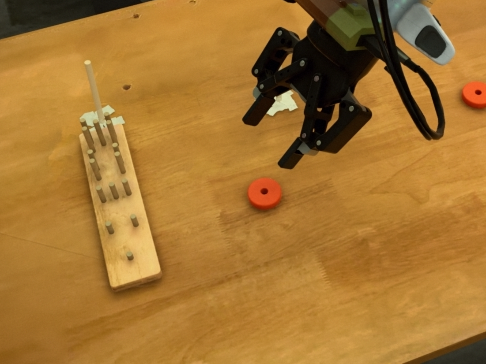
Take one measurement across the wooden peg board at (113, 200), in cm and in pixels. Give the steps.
True span ~ 5.2 cm
Edge pixels: (93, 206), (141, 194)
Span in pixels = sqrt((141 - 93)**2 + (206 - 194)**2) = 49 px
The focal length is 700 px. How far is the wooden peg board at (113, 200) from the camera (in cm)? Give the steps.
Depth = focal length * true span / span in pixels = 700 * 5.2 / 49 = 74.3 cm
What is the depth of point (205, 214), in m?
0.761
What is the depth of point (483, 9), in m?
0.953
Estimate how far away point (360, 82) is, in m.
0.875
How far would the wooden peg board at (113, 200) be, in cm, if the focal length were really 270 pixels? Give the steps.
Depth = focal length * true span / span in pixels = 270 * 5.2 / 49 = 28.7 cm
